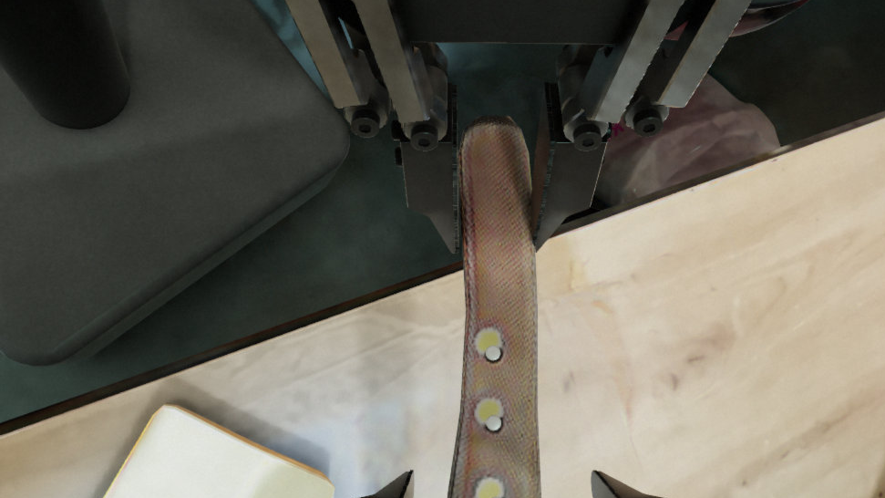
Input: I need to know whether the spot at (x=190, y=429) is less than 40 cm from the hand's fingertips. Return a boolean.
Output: True
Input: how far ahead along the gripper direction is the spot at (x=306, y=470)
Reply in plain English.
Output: Projected onto the approach axis, the distance from the fingertips to the spot at (x=306, y=470) comes to 132 mm.
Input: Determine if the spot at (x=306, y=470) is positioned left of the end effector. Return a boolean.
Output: True
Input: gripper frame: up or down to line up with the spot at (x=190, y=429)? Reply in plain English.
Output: In the gripper frame, pointing straight at the spot at (x=190, y=429) requires the gripper to move down.
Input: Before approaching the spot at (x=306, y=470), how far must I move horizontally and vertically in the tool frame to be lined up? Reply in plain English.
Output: To center the spot at (x=306, y=470) on the tool axis, the gripper moves 91 mm left and 52 mm down.
